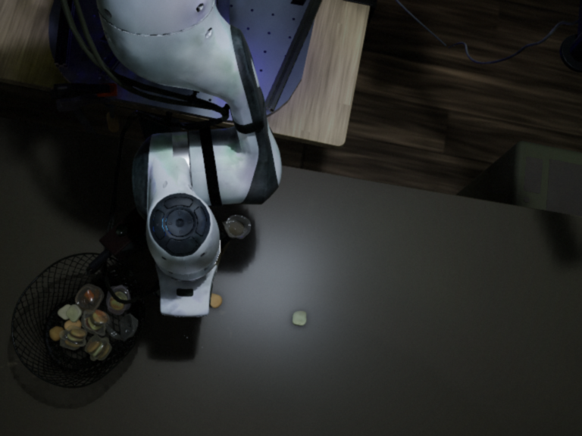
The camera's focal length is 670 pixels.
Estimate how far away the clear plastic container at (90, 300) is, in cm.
107.2
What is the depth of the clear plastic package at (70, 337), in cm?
105.7
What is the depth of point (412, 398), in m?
1.090
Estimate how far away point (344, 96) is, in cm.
126.4
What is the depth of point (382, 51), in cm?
226.7
